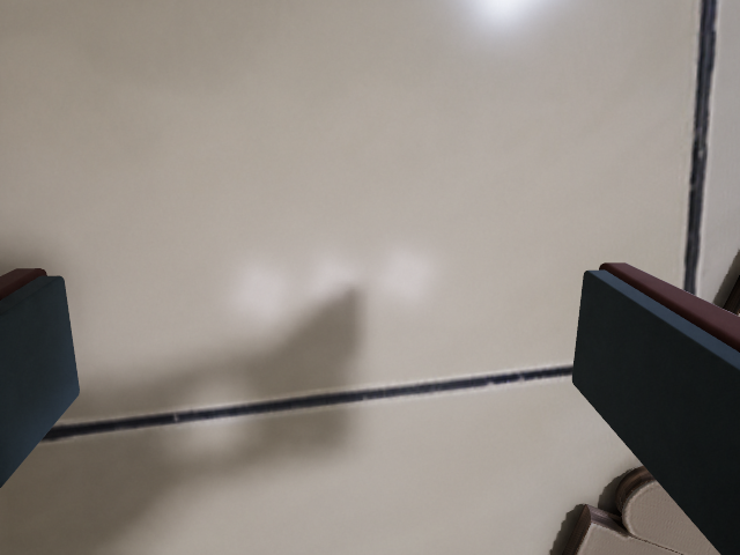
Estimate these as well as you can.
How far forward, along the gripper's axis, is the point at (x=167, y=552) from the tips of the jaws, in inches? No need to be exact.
3 in
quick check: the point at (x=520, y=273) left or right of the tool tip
right
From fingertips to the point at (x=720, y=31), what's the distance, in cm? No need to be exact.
15 cm
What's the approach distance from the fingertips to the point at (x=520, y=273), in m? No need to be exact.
0.08 m
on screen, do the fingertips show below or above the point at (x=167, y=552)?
above
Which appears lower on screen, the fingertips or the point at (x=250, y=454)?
the point at (x=250, y=454)
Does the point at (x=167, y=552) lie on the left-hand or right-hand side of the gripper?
left
